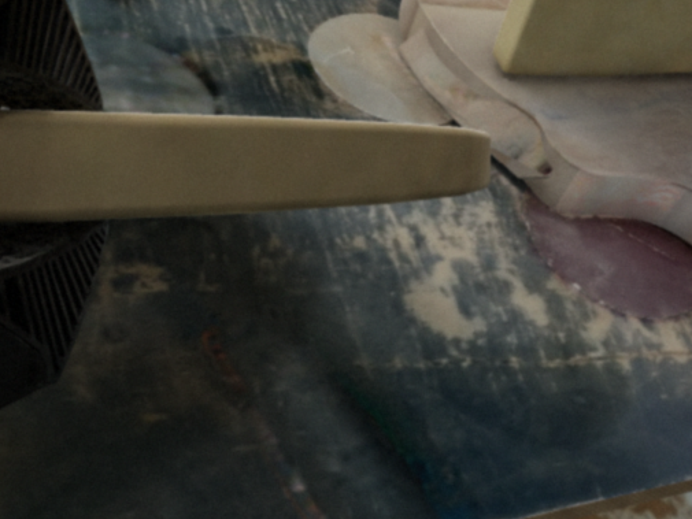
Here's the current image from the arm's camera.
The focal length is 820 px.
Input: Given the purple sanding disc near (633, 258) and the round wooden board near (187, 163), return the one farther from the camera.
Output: The purple sanding disc lies farther out.
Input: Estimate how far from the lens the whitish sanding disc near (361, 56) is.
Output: That's 577 mm.
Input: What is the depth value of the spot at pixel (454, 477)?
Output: The depth is 379 mm.
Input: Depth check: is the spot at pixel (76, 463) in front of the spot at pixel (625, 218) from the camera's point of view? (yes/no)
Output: Yes.
